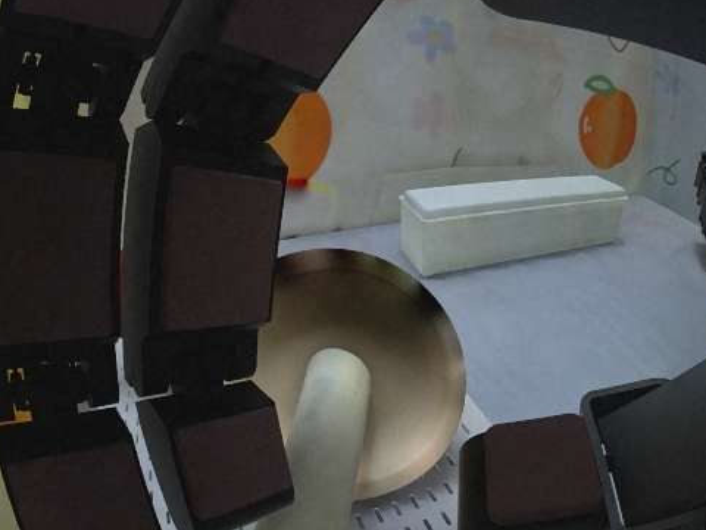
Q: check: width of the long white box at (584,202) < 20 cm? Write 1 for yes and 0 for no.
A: 1
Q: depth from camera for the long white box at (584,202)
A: 19.7 in.
